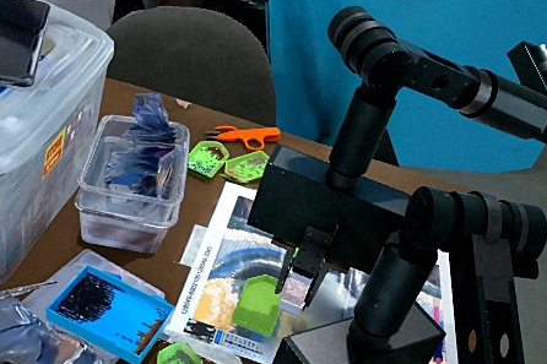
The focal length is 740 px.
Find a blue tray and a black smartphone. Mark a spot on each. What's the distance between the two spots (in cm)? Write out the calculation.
Blue tray: at (99, 315), depth: about 77.0 cm
Black smartphone: at (0, 39), depth: about 81.6 cm
Gap across the image: about 31.7 cm
Depth gap = 81.6 - 77.0 = 4.6 cm
Straight-line distance = sqrt(gap across the image^2 + depth gap^2) = sqrt(31.7^2 + 4.6^2) = 32.0 cm
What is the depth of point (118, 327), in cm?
76.2
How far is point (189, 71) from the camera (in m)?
1.488
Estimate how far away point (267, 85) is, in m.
1.548
